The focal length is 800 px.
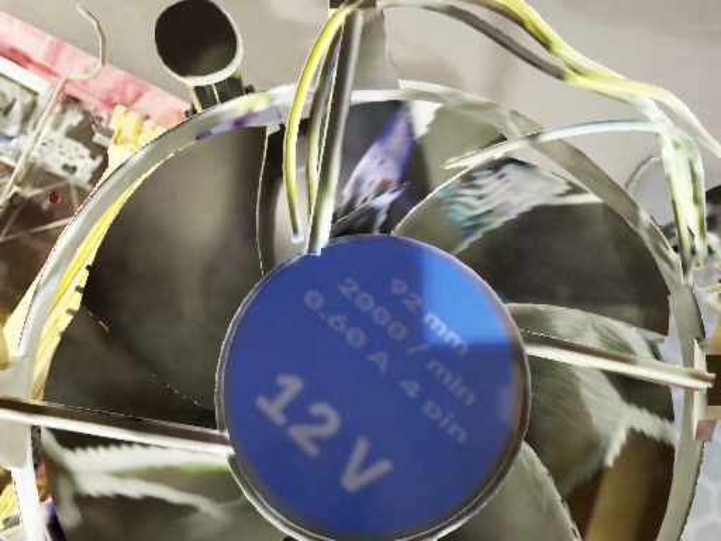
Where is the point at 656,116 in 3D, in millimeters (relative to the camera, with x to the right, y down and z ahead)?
(36, -19, 96)

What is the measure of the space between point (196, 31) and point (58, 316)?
14.4 centimetres

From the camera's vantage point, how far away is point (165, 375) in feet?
0.34

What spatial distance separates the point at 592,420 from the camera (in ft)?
0.32

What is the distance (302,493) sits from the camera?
82mm

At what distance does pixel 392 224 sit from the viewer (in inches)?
3.74

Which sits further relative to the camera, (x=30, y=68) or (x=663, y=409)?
(x=30, y=68)

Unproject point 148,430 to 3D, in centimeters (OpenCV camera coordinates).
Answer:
(-2.2, 1.7, 8.3)

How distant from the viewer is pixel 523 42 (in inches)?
10.46

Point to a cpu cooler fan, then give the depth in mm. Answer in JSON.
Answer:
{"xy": [255, 295], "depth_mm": 87}

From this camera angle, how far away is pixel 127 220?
0.10 meters

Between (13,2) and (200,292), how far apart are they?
0.22m

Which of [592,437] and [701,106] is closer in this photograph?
[592,437]

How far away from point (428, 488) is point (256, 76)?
20.5cm

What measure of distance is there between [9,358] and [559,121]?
7.87 inches

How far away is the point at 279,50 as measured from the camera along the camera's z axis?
266 millimetres

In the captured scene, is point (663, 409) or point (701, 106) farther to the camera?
point (701, 106)

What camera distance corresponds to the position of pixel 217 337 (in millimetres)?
98
